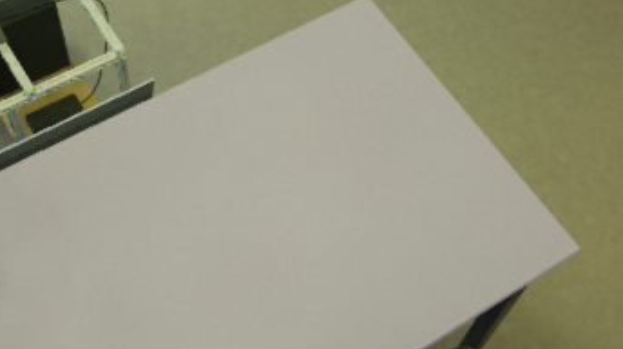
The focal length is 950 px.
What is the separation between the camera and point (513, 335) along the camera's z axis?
2.44 m

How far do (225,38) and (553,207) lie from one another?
1064 millimetres

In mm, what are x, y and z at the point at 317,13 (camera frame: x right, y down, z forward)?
(19, -489, 2911)

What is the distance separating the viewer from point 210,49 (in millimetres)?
2813

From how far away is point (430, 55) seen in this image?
286.7cm

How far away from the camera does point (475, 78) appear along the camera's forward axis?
111.70 inches

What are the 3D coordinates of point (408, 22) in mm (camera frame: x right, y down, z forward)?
(294, -462, 2921)

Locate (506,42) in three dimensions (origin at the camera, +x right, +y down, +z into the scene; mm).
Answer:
(589, -399, 2913)

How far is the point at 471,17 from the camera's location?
295.1 cm

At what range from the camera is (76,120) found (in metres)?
1.84

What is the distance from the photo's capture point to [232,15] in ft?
9.46

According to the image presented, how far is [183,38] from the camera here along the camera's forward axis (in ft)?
9.27

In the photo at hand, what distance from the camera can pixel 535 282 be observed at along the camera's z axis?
8.280 ft
